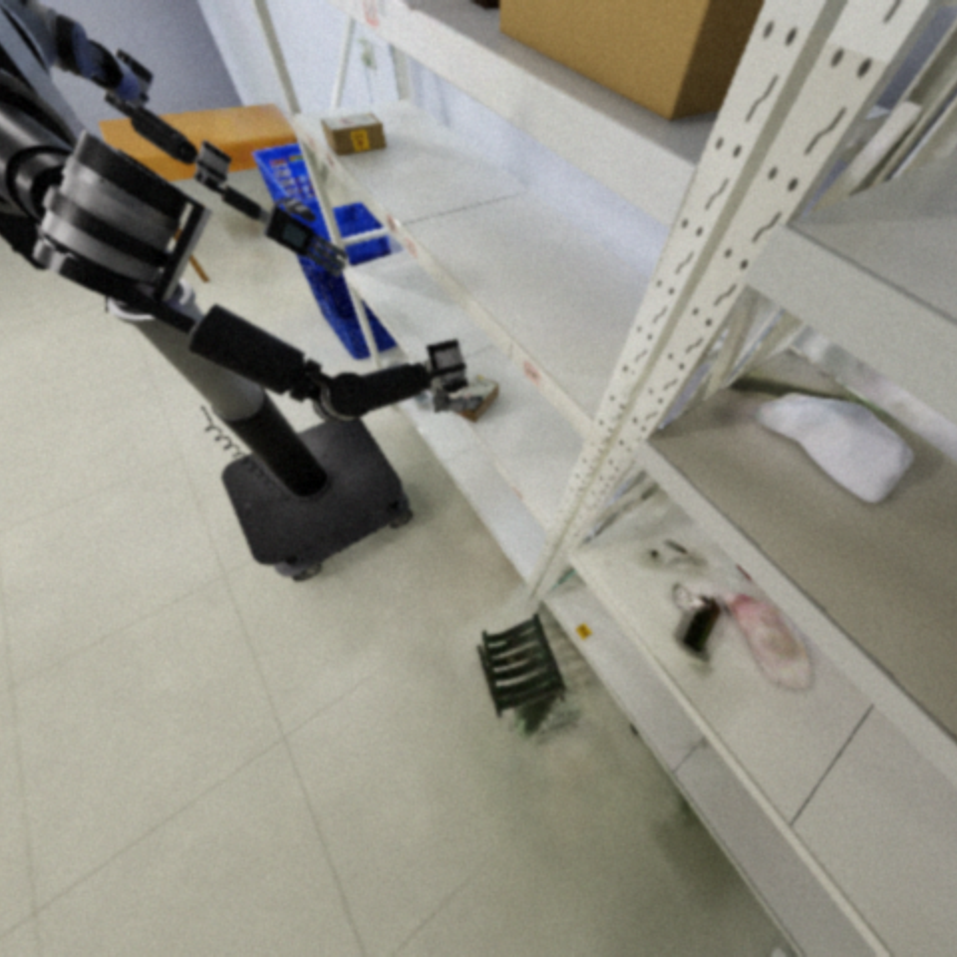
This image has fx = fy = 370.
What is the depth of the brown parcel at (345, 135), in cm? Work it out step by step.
Real span ≈ 15.6 cm
Edges: (325, 138), (382, 130)
Span in the image = sqrt((382 - 325)^2 + (138 - 130)^2) = 58 px
Distance from the camera = focal length * real span / span in the image = 370 * 15.6 / 58 = 99.5 cm
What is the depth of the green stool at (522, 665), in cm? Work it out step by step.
Real span ≈ 27.3 cm
Edges: (486, 676), (554, 656)
Span in the image = sqrt((554 - 486)^2 + (676 - 656)^2) = 71 px
Distance from the camera = focal length * real span / span in the image = 370 * 27.3 / 71 = 142.3 cm
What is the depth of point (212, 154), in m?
1.04
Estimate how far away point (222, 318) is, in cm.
52.3
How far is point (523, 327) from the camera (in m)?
0.74
